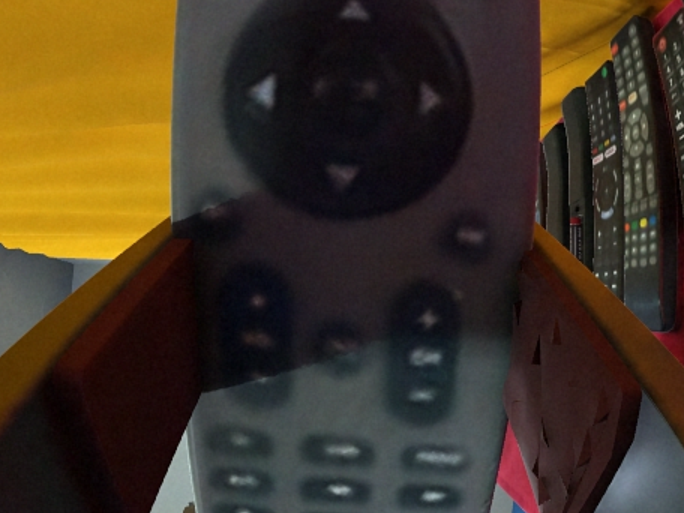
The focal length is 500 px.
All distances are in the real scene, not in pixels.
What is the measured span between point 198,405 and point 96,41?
16.18 inches

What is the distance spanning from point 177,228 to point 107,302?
1.9 centimetres

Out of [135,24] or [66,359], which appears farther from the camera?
[135,24]

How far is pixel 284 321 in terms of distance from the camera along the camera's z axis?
63 millimetres

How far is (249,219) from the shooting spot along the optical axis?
0.202 feet

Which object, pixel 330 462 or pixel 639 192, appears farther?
pixel 639 192

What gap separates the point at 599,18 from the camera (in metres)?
0.301

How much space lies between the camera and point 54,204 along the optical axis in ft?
3.114

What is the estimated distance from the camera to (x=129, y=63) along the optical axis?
1.358ft

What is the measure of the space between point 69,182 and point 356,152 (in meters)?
0.922

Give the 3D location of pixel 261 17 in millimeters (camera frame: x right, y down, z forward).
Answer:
(-10, -30, 57)

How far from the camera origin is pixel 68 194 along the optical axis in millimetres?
910

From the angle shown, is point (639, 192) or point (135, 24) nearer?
point (639, 192)

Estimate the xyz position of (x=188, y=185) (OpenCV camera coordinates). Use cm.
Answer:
(-2.0, -0.9, 6.1)

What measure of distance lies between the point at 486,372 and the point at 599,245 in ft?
1.050

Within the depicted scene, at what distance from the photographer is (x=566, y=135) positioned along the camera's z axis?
16.07 inches

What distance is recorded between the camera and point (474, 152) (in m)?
0.058
